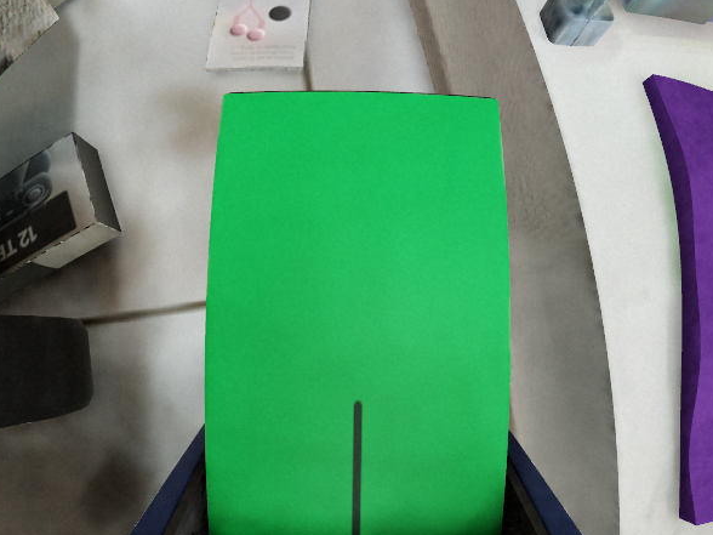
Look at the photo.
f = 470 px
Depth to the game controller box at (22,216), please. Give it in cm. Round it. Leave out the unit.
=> 26
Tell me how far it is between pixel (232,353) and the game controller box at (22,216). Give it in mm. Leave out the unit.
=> 259
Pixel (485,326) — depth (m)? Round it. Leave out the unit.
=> 0.09
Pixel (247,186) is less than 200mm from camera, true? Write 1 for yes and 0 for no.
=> 1
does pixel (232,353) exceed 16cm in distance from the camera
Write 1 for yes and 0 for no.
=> 0
